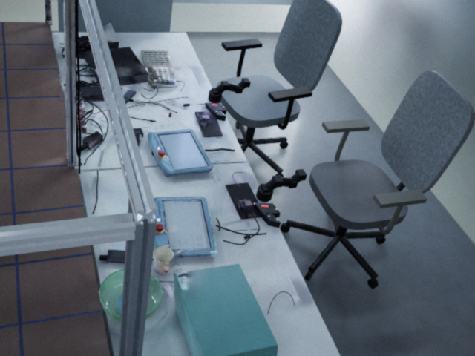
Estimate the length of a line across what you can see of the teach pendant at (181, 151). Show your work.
True size ≈ 24.1 cm
Opposite edges: (153, 155), (204, 149)
Apparent size = √((204 − 153)² + (155 − 149)²) = 51 px
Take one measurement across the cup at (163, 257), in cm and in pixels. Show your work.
True size ≈ 9.6 cm
Opposite edges: (163, 247), (163, 274)
Apparent size = 274 − 247 = 27 px
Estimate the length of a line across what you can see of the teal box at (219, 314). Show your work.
True size ≈ 27.1 cm
Opposite edges: (179, 321), (260, 309)
Apparent size = √((260 − 179)² + (321 − 309)²) = 82 px
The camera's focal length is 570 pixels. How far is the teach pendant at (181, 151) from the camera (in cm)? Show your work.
Depth = focal length × true size ÷ apparent size = 570 × 24.1 ÷ 51 = 269.4 cm
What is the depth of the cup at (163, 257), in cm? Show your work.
Depth = focal length × true size ÷ apparent size = 570 × 9.6 ÷ 27 = 202.7 cm
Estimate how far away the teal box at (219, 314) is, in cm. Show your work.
Depth = focal length × true size ÷ apparent size = 570 × 27.1 ÷ 82 = 188.4 cm
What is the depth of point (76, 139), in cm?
223.8
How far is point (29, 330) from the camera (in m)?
1.691
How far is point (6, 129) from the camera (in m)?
2.365
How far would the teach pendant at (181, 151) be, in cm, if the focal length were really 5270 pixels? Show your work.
Depth = focal length × true size ÷ apparent size = 5270 × 24.1 ÷ 51 = 2490.3 cm
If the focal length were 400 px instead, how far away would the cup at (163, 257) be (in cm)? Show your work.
Depth = focal length × true size ÷ apparent size = 400 × 9.6 ÷ 27 = 142.2 cm
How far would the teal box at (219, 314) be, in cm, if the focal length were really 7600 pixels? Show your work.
Depth = focal length × true size ÷ apparent size = 7600 × 27.1 ÷ 82 = 2511.7 cm
